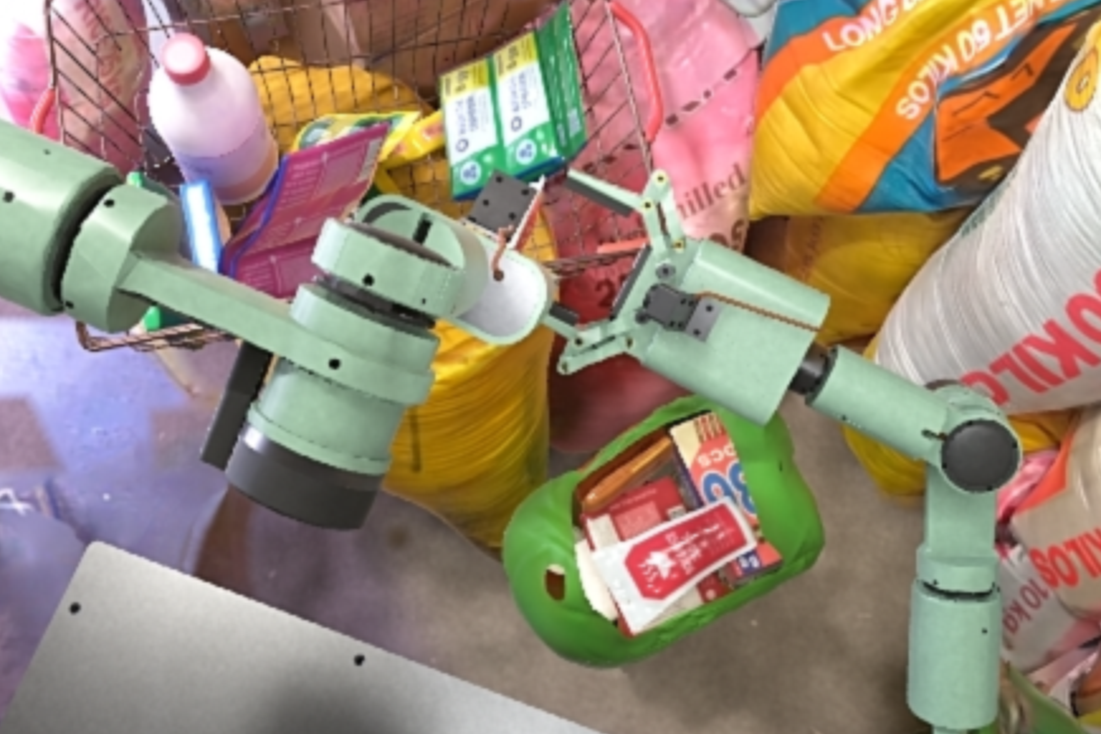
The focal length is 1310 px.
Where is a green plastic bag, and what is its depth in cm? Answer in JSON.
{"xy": [535, 545], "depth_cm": 125.0}
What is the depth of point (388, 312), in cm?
46.2
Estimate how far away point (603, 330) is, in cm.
87.6
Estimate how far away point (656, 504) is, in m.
1.337
